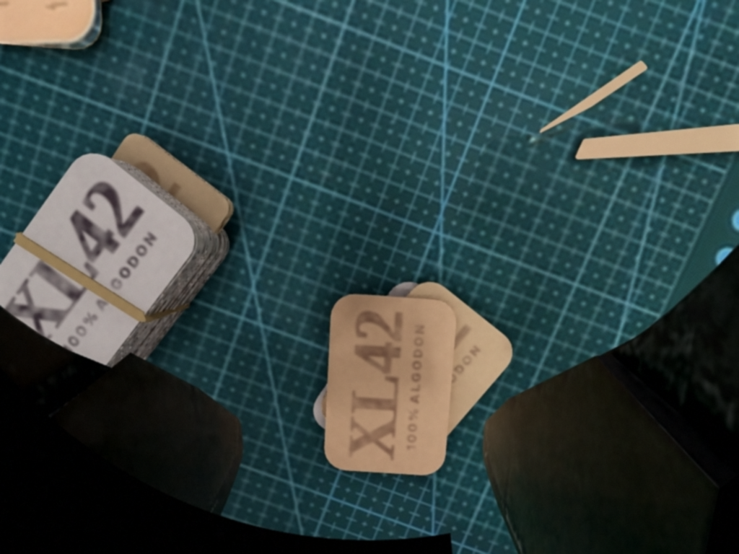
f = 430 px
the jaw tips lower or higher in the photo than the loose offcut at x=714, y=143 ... lower
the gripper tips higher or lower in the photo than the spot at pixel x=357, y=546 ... higher
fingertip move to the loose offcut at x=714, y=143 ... right: 110 millimetres, then up: 63 millimetres, then forward: 48 millimetres
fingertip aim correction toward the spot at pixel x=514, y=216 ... right: 50 millimetres, then up: 41 millimetres
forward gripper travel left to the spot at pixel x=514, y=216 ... 48 millimetres
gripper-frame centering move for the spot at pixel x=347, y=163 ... left: 4 millimetres, then up: 57 millimetres
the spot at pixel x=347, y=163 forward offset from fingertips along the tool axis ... 51 millimetres
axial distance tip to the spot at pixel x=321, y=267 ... 46 millimetres
